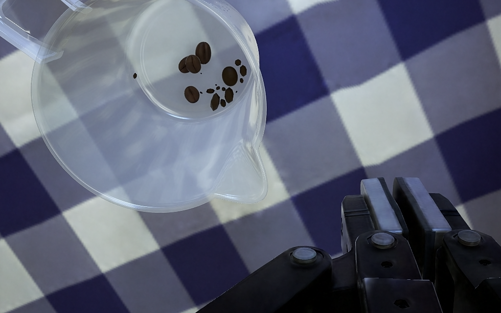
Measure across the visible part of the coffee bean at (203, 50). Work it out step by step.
Real size: about 1.1 cm
Edge pixels: (203, 41), (203, 64)
Apparent size = 64 - 41 = 23 px
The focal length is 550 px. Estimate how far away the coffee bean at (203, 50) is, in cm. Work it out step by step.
Distance from the camera = focal length * real size / apparent size = 550 * 1.1 / 23 = 26.3 cm
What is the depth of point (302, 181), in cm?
29.2
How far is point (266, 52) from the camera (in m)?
0.268
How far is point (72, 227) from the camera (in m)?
0.312
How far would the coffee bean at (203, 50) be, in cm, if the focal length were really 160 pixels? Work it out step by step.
Distance from the camera = focal length * real size / apparent size = 160 * 1.1 / 23 = 7.7 cm
